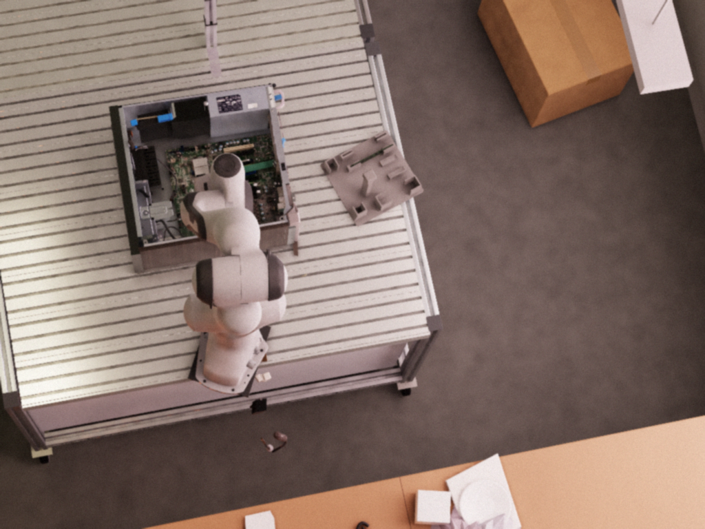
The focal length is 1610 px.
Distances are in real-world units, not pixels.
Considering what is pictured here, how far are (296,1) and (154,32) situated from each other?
0.421 m

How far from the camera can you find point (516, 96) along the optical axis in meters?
5.528

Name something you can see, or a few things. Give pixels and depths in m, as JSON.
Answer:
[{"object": "grey parts holder tray", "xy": [376, 193], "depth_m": 4.521}, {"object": "flat white square", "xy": [487, 503], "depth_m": 4.374}, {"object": "small white box", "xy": [439, 510], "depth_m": 4.325}]

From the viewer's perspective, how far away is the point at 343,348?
4394 mm

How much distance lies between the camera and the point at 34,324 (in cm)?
436.2

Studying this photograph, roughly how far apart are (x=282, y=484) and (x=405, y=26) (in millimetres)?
1643

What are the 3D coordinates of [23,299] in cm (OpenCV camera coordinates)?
(-89.4, 9.4, 436.6)

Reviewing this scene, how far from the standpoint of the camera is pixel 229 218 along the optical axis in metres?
3.759

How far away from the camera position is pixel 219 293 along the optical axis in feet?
12.070

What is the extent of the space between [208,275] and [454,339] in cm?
174.8

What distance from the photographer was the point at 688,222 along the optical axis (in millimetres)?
5445

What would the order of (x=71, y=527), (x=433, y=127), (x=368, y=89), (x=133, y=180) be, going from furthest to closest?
(x=433, y=127) → (x=71, y=527) → (x=368, y=89) → (x=133, y=180)

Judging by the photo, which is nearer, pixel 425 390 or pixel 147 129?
pixel 147 129

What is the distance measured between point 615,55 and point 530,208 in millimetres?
580

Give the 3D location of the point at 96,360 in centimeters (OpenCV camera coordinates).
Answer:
(-69.1, 25.9, 433.4)

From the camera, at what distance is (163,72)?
458.0cm

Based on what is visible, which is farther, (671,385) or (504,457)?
(671,385)

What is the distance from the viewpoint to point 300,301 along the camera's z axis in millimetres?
4422
